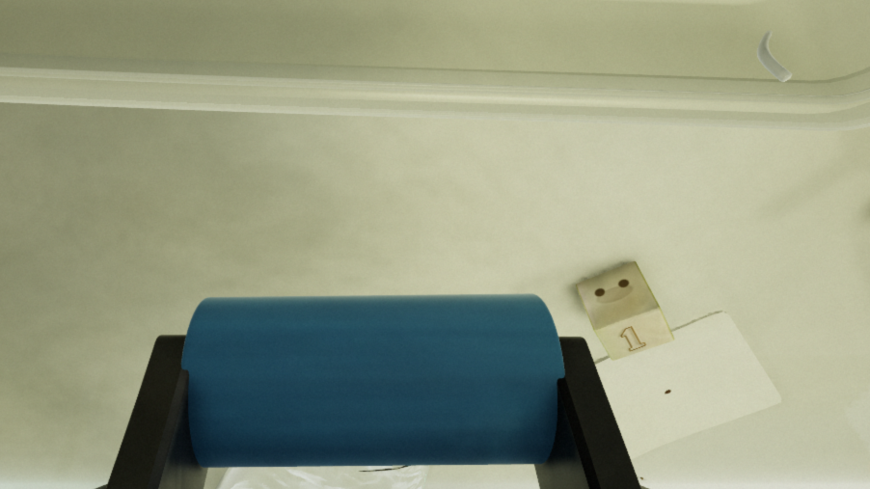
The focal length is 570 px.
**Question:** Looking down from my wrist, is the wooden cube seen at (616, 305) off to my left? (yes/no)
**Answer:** No.

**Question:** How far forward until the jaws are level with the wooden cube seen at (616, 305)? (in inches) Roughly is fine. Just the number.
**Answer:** 4

